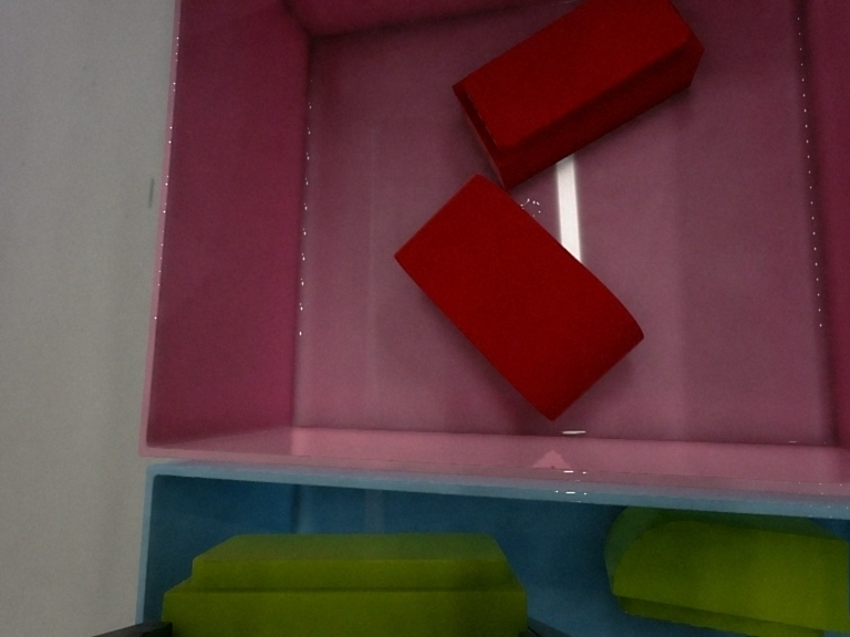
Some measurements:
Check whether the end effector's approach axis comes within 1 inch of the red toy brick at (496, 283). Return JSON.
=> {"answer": false}
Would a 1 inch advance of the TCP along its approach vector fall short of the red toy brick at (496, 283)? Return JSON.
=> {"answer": true}
